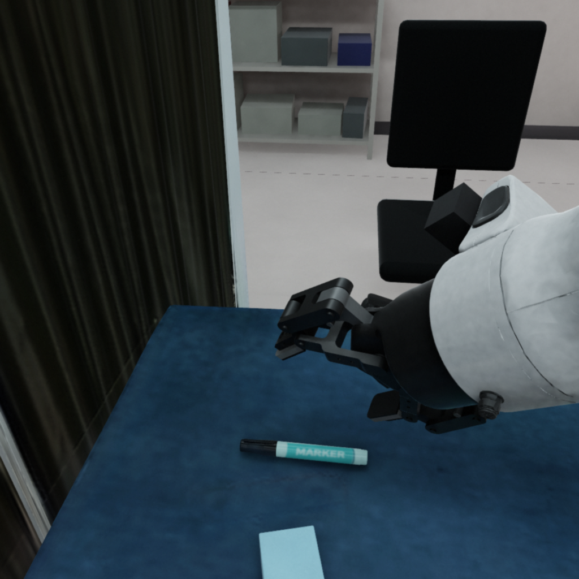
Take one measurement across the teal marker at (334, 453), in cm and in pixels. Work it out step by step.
Actual span ≈ 10.1 cm
Edge pixels: (275, 448), (367, 457)
Span in the image = √((367 − 275)² + (457 − 448)²) = 92 px
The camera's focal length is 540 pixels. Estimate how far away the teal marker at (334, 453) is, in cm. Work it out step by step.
Depth = focal length × actual span ÷ span in the image = 540 × 10.1 ÷ 92 = 59.3 cm
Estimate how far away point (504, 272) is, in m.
0.23
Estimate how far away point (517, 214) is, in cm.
27.6
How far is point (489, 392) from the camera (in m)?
0.26
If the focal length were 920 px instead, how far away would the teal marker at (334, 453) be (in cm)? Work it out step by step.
Depth = focal length × actual span ÷ span in the image = 920 × 10.1 ÷ 92 = 101.0 cm
